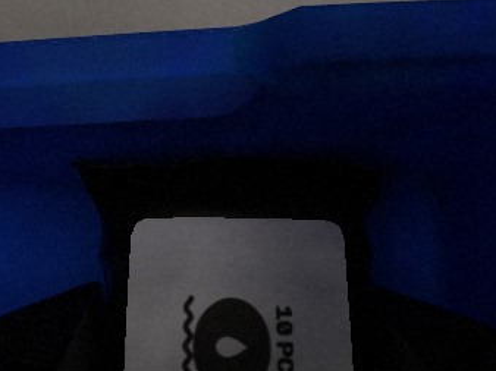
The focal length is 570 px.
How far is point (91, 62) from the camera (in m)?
0.117
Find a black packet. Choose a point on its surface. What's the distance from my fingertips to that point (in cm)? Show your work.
Where the fingertips would meet: at (225, 310), depth ≈ 17.5 cm
Black packet: at (282, 279), depth ≈ 14.0 cm
Ahead = object depth − fingertip depth = 14.0 − 17.5 = -3.5 cm
Right of the fingertips ≈ 1.2 cm
Down from the fingertips ≈ -1.6 cm
Distance = √(ahead² + right² + down²) = √((-3.5)² + 1.2² + (-1.6)²) = 4.0 cm
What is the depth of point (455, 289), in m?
0.167
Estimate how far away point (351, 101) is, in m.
0.123
